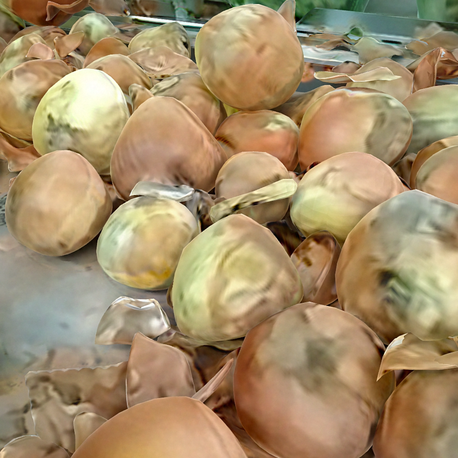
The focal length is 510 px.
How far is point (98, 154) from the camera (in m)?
0.44
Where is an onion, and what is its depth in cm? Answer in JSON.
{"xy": [243, 290], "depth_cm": 29.9}
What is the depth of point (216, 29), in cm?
44.0
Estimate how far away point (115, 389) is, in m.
0.31
